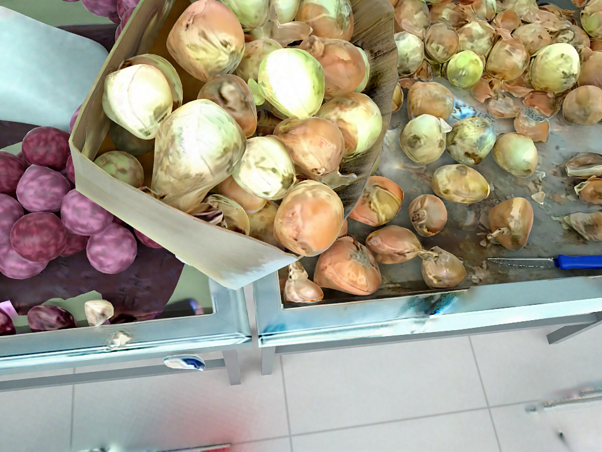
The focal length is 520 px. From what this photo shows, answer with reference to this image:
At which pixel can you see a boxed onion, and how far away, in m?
(203, 37), 0.646 m

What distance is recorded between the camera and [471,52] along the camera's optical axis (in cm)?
109.7

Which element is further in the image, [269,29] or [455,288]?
[455,288]

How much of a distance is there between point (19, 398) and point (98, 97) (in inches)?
47.93

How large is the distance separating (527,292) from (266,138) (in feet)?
1.707

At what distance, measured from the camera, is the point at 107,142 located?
0.749m

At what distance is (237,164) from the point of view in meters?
0.636

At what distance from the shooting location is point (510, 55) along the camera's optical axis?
109.5 cm

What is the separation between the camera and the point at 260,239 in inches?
29.13

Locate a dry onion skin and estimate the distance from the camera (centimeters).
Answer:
(548,105), 113.0 centimeters

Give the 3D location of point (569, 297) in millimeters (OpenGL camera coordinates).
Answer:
(452, -120, -879)

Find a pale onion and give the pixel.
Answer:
(521, 160)

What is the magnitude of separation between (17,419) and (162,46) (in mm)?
1184

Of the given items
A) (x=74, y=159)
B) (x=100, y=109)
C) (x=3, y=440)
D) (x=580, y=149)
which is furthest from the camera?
(x=3, y=440)

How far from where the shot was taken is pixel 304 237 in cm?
63.5

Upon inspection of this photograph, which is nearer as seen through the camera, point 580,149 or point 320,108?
point 320,108

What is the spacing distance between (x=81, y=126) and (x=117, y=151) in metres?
0.134

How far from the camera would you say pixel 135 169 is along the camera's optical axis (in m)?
0.706

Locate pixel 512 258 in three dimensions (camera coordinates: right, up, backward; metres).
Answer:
(0.389, -0.060, -0.962)

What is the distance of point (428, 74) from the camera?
1.140m
